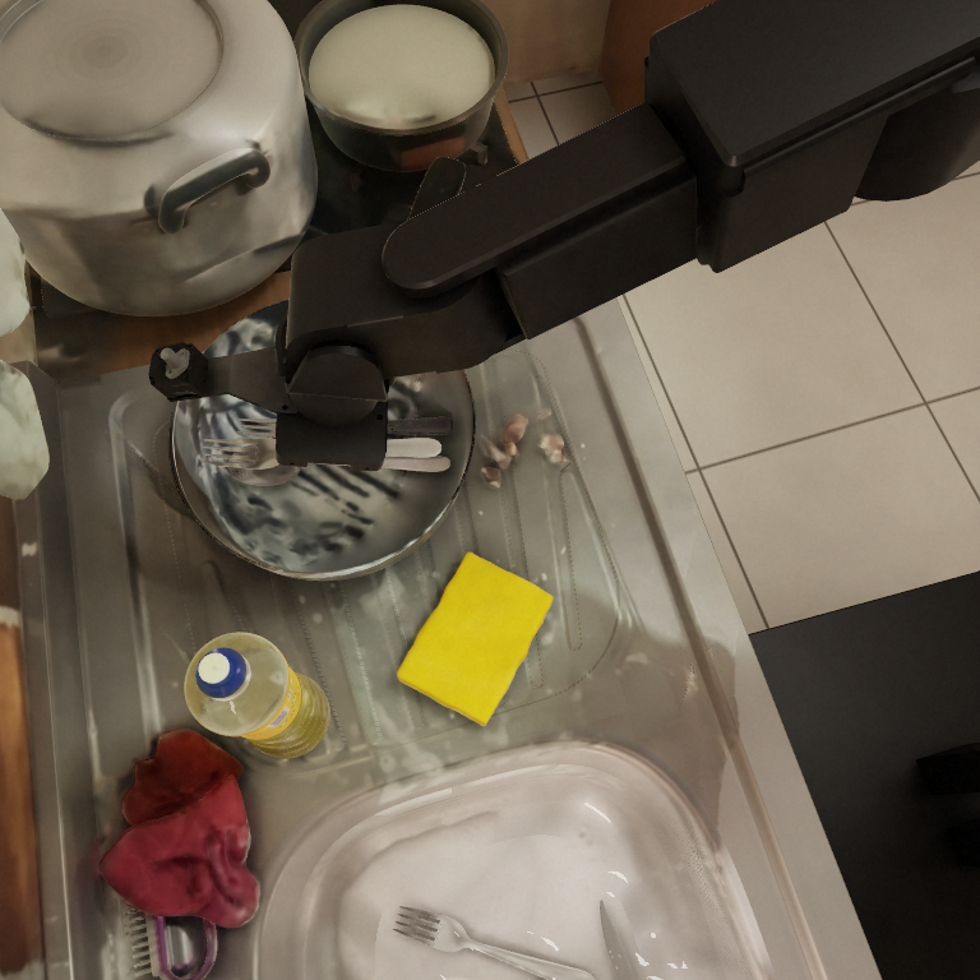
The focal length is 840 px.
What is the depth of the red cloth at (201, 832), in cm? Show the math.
Real size ~ 9.4 cm
Opposite edges: (121, 804), (248, 849)
Apparent size = sqrt((248 - 121)**2 + (849 - 804)**2) = 135 px
Depth = focal length * real size / apparent size = 840 * 9.4 / 135 = 58.5 cm
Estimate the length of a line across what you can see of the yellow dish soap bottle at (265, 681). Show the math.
Real size ~ 4.9 cm
Opposite edges: (238, 736), (280, 652)
Apparent size = sqrt((280 - 238)**2 + (736 - 652)**2) = 94 px
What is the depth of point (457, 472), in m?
0.69
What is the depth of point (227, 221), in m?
0.66
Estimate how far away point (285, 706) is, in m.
0.48
